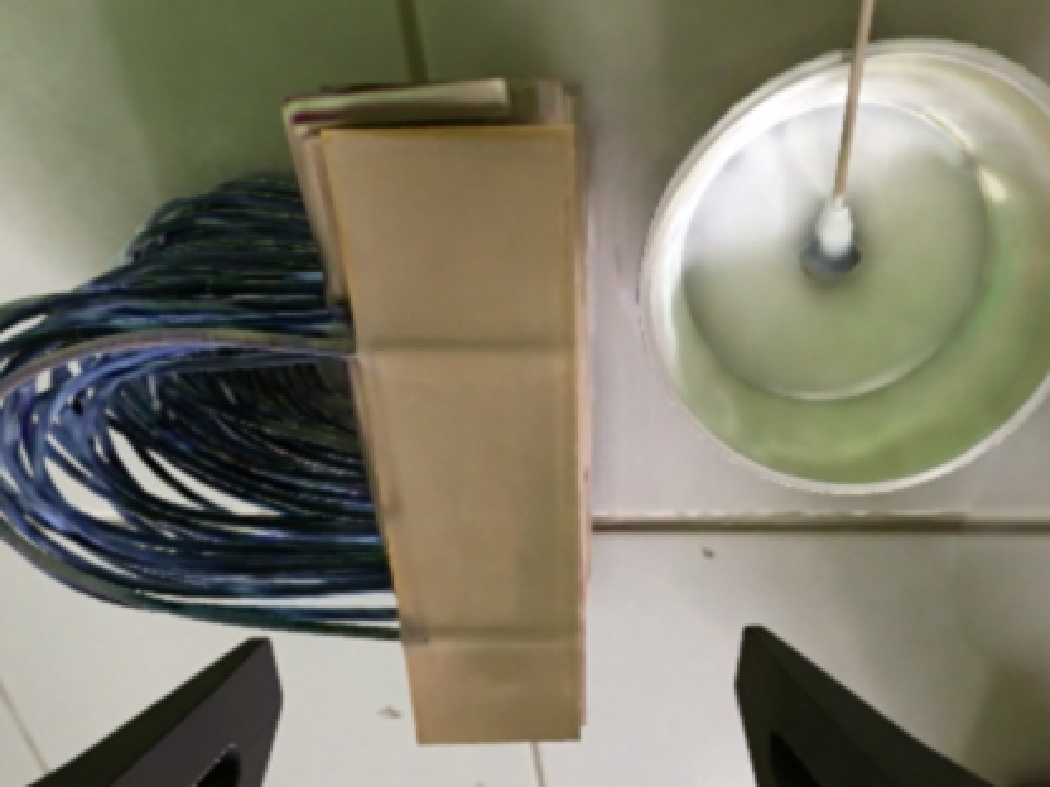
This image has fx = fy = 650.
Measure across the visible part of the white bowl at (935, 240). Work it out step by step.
Physical size ≈ 10.6 cm
Opposite edges: (724, 111), (1029, 415)
Size in the image = √((1029 − 724)² + (415 − 111)²) = 431 px
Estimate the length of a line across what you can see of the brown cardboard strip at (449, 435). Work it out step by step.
Physical size ≈ 4.5 cm
Opposite edges: (374, 437), (577, 433)
Size in the image = √((577 − 374)² + (437 − 433)²) = 203 px
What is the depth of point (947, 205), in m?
0.180
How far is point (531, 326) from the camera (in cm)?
12.8
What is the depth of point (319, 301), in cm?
13.8
